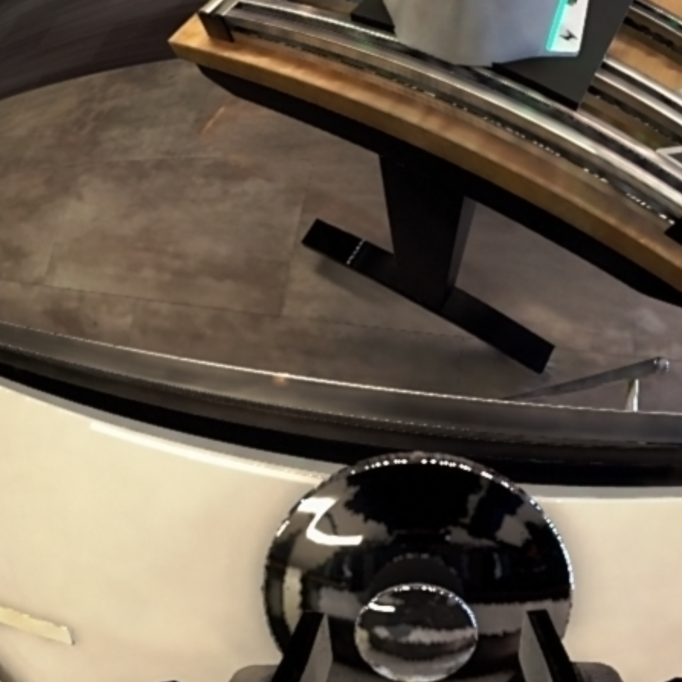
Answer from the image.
In terms of distance to the camera, between the spot at pixel column 234, row 373 and the spot at pixel column 109, row 270 the larger belongs to the spot at pixel column 109, row 270.
The distance from the spot at pixel column 577, row 496 to the spot at pixel column 109, row 270 is 138.9 cm.
Looking through the camera, the spot at pixel column 577, row 496 is about 16.4 cm away.
Measured in 3D, the distance from the spot at pixel column 252, row 315 to the spot at pixel column 234, row 373 is 89.7 cm.
Between the spot at pixel column 377, row 11 and the spot at pixel column 252, row 315, the greater distance from the camera belongs to the spot at pixel column 252, row 315.
The spot at pixel column 214, row 510 sits 18.6 cm from the camera.
